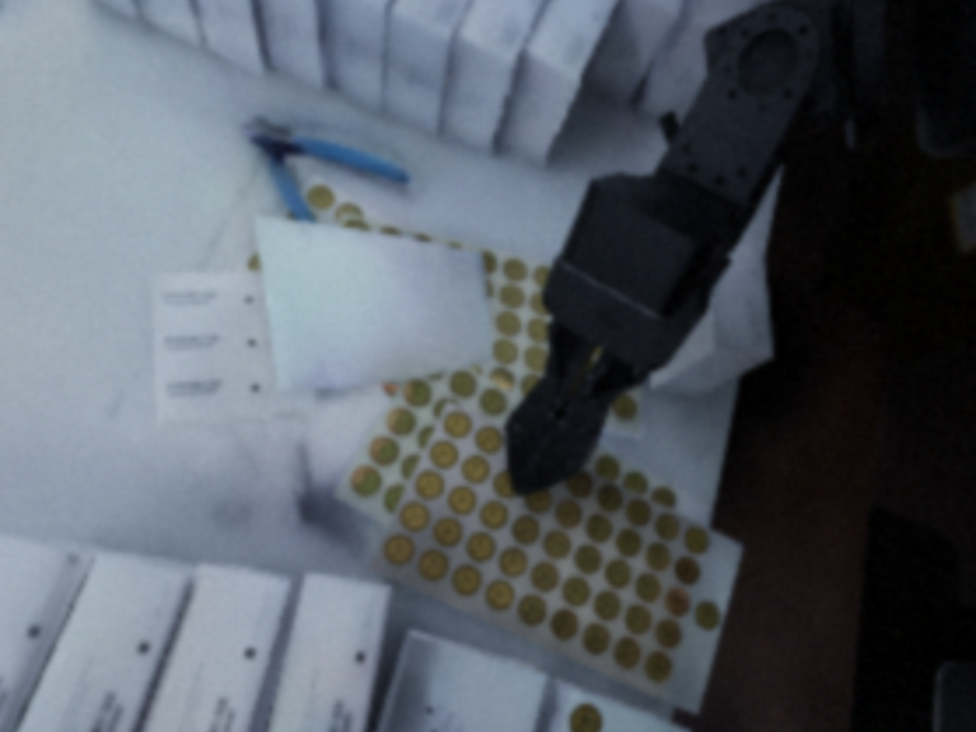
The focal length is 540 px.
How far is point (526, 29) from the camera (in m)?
0.401
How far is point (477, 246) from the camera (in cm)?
44.7
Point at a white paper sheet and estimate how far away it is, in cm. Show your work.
Pixel: (362, 334)
Opposite edges: (266, 304), (485, 284)
Span in pixels = √((485 − 266)² + (304 − 284)²) = 220 px
True span ≈ 16.7 cm
Distance from the camera = focal length × true span / span in pixels = 540 × 16.7 / 220 = 41.0 cm
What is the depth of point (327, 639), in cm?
27.8
